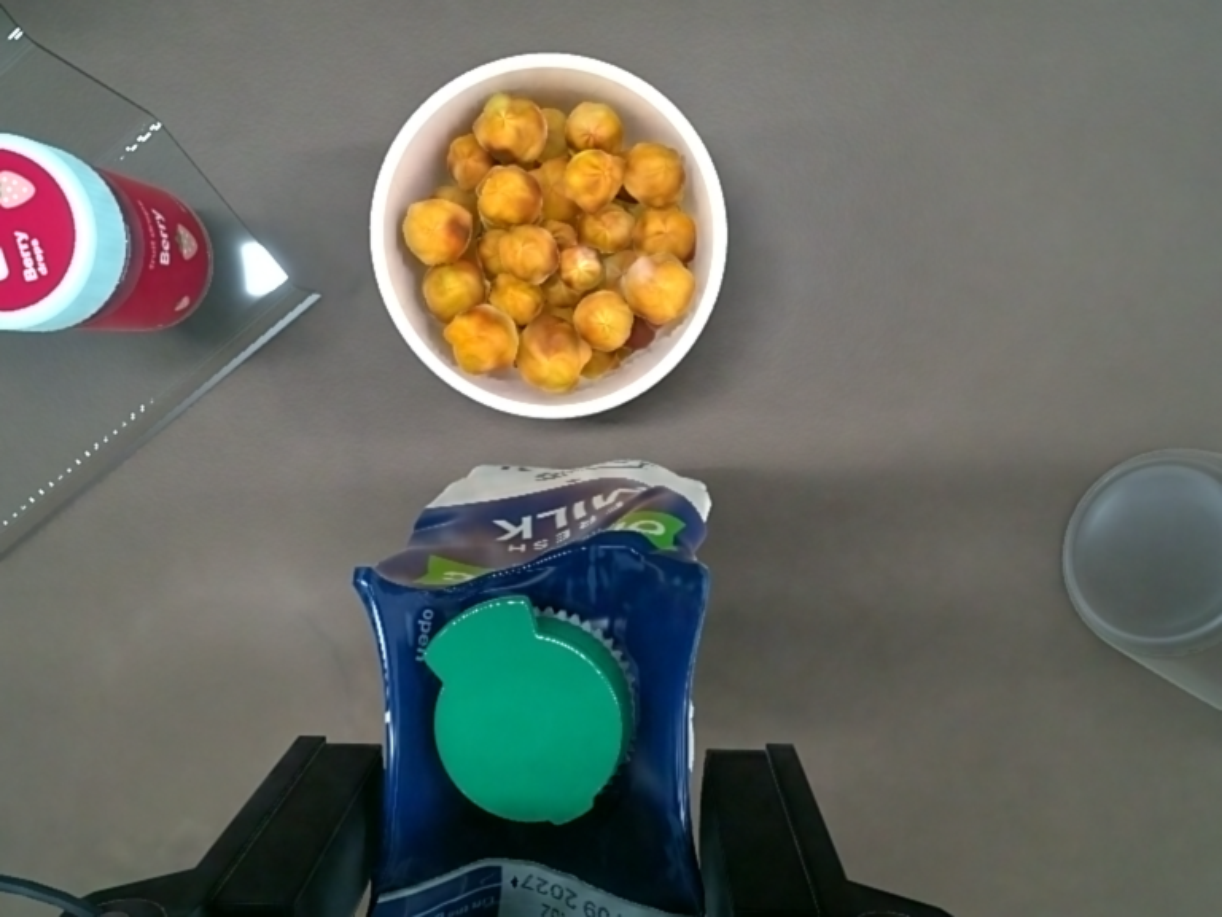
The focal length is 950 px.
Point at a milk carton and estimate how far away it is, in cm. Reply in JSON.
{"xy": [505, 795], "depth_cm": 14.9}
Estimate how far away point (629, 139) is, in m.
0.347
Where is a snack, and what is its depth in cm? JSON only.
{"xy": [439, 234], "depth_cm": 31.2}
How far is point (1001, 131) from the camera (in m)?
0.371
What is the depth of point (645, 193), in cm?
31.2
